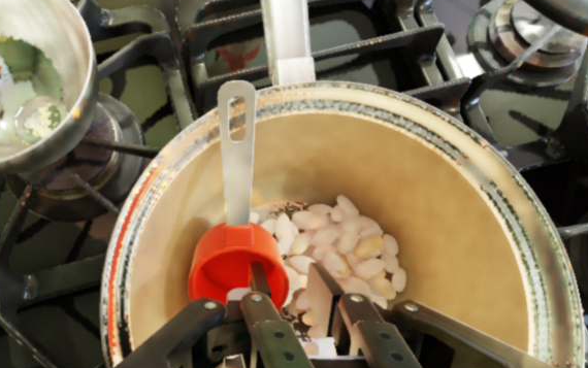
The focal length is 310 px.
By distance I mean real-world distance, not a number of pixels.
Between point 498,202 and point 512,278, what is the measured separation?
3.4 centimetres

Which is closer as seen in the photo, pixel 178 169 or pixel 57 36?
pixel 178 169

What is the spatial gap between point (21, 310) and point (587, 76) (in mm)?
483

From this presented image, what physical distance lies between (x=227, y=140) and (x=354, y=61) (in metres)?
0.25

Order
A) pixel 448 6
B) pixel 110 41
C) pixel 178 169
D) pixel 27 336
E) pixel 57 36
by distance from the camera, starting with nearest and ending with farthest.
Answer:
pixel 178 169
pixel 27 336
pixel 57 36
pixel 110 41
pixel 448 6

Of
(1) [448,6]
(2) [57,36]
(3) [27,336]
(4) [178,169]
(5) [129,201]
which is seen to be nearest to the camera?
(5) [129,201]

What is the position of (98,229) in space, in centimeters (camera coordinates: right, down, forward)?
(-17.1, 3.8, 23.3)

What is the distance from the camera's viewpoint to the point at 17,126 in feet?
0.64

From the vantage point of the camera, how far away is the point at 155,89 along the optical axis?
291mm

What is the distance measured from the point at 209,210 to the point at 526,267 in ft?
0.51

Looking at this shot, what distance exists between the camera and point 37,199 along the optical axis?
22.4cm

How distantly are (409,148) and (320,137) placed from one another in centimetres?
4.2

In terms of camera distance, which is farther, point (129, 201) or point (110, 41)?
point (110, 41)

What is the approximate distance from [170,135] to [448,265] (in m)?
0.23

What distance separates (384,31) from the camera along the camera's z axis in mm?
369

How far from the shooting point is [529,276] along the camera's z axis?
0.15m

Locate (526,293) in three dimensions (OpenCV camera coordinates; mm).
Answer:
(91, 48, 152)

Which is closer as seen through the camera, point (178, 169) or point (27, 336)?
point (178, 169)

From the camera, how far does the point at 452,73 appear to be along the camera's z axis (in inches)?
12.94

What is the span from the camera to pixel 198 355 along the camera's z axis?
0.11m

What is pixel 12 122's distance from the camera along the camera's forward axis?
0.19 meters

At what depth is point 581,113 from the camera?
30.7 cm

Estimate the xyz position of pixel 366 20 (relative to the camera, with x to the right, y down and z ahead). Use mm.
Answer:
(58, -158, 370)
